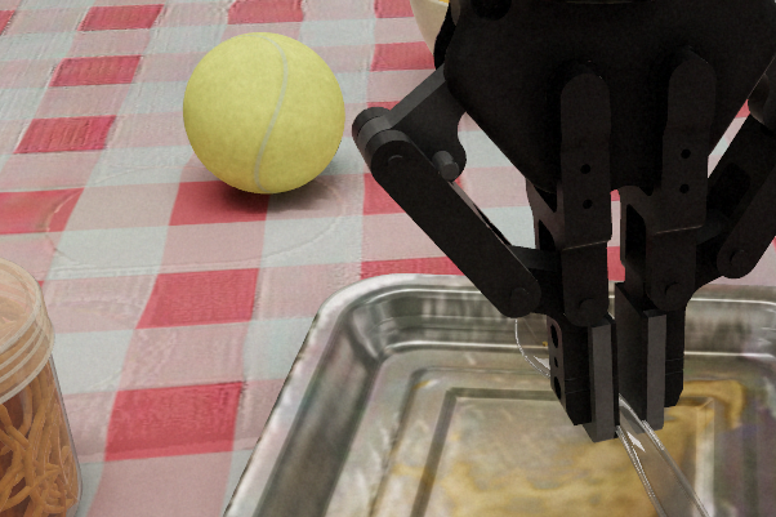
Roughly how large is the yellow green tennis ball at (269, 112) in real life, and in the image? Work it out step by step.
True size ≈ 6.5 cm
Opposite edges: (183, 112), (345, 112)
Size in pixels = 345 - 183 = 162 px
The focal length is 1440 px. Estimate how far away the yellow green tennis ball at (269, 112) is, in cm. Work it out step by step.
Depth = focal length · true size / size in pixels = 1440 · 6.5 / 162 = 57.8 cm
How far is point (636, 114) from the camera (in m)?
0.344
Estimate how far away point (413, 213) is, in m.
0.338
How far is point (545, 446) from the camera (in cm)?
45.8
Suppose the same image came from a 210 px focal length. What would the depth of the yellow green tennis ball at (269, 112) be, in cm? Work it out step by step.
Depth = focal length · true size / size in pixels = 210 · 6.5 / 162 = 8.4 cm
